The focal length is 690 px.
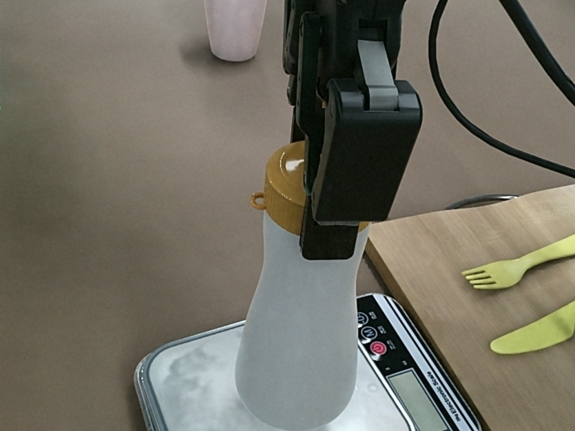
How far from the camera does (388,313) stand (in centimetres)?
51.7

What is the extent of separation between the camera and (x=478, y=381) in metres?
0.48

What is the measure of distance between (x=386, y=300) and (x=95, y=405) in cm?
22.1

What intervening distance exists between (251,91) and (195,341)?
378mm

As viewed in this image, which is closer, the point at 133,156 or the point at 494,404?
the point at 494,404

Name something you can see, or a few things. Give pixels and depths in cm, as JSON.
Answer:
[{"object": "yellow knife", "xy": [564, 323], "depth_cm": 52.0}, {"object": "white sauce bottle", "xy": [295, 343], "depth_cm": 34.3}, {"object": "yellow fork", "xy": [509, 277], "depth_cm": 55.4}, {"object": "pink cup", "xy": [239, 5], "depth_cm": 76.0}]

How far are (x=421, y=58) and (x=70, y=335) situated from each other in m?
0.57

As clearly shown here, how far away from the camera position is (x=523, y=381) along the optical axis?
0.48 meters

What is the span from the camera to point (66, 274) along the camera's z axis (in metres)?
0.55

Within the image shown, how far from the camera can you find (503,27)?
37.71 inches

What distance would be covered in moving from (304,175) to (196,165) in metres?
0.41

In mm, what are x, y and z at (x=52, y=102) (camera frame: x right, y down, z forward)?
(-243, -118, 725)

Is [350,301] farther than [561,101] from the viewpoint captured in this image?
No

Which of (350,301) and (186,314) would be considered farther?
(186,314)

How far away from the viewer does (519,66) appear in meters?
0.88

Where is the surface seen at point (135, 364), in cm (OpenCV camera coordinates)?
(-10.6, 10.4, 49.0)

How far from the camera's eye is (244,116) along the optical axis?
0.73 metres

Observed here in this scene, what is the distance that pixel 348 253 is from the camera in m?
0.29
